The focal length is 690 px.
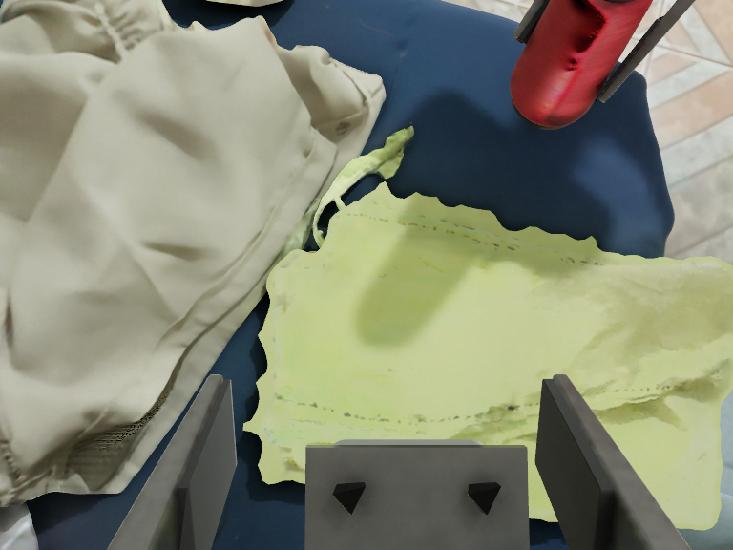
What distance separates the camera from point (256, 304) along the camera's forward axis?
0.488 metres

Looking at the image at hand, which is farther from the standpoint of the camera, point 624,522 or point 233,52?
point 233,52

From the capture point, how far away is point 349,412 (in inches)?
18.20

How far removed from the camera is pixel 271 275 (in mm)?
481

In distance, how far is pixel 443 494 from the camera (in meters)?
0.083

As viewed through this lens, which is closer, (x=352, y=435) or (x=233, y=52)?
(x=233, y=52)

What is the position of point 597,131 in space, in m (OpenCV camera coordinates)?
(0.176, -0.109, 0.522)

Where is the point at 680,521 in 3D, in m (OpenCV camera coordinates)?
(0.208, 0.164, 0.457)

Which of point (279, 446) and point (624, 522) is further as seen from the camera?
point (279, 446)

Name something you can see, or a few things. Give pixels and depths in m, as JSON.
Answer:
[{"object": "yellow green fabric strip", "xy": [351, 173], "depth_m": 0.506}]

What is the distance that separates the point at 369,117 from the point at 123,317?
227 millimetres

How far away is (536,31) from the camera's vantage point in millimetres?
399

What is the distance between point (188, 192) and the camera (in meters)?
0.444

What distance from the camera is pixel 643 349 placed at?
472mm

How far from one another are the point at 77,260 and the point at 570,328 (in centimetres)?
32.2

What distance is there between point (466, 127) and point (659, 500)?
29.5 centimetres

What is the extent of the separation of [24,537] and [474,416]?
0.960ft

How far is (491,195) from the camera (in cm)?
51.1
